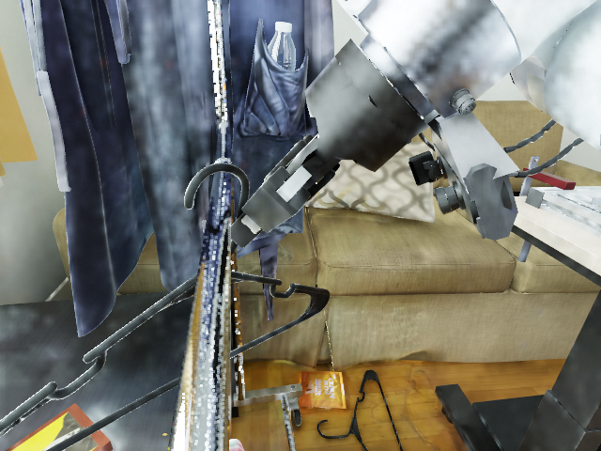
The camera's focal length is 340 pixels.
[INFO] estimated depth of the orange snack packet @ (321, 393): 107.8cm
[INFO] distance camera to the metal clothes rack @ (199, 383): 10.9cm
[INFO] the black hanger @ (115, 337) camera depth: 25.6cm
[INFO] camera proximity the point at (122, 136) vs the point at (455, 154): the point at (455, 154)
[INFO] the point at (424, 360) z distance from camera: 123.9cm
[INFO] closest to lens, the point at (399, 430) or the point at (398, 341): the point at (399, 430)
